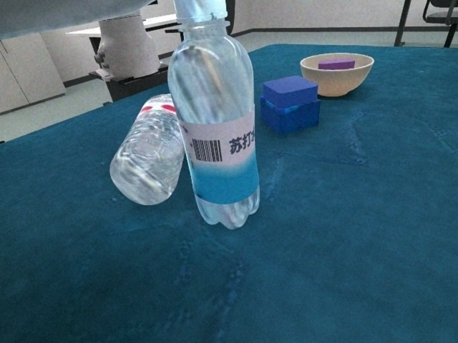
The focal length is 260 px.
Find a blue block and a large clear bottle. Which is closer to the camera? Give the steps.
Blue block: at (298, 100), depth ≈ 34.1 cm
Large clear bottle: at (140, 166), depth ≈ 22.9 cm
Depths: 22.9 < 34.1
Answer: large clear bottle
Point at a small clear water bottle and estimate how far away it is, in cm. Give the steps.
Pixel: (211, 148)
Opposite edges: (203, 21), (231, 229)
Size in pixels = sqrt((231 - 203)^2 + (229 - 21)^2) = 210 px
True size ≈ 15.0 cm
Distance from the camera = focal length * true size / size in pixels = 260 * 15.0 / 210 = 18.6 cm
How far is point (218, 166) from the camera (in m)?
0.183
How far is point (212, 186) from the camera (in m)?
0.195
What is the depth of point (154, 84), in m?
0.740
